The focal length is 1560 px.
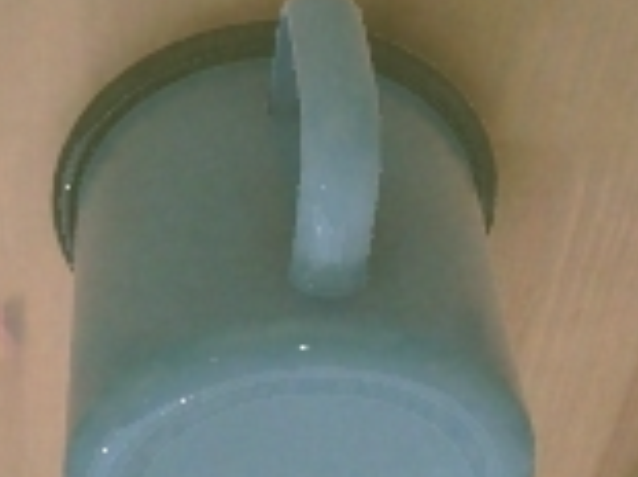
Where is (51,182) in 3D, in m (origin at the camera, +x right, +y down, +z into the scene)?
(-0.054, -0.011, 0.318)

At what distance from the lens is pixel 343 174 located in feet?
0.77

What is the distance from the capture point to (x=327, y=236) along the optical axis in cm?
23.8

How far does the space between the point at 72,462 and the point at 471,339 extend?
0.224ft

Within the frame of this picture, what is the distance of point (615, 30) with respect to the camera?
0.30 m

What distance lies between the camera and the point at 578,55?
0.31 meters

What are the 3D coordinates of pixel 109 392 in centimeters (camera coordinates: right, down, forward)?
(-3.3, 2.4, 24.8)

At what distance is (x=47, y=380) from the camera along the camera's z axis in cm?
35.6

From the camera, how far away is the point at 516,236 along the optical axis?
338 mm

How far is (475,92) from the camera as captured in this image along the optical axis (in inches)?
12.23

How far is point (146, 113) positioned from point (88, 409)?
65 millimetres

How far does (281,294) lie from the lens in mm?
245
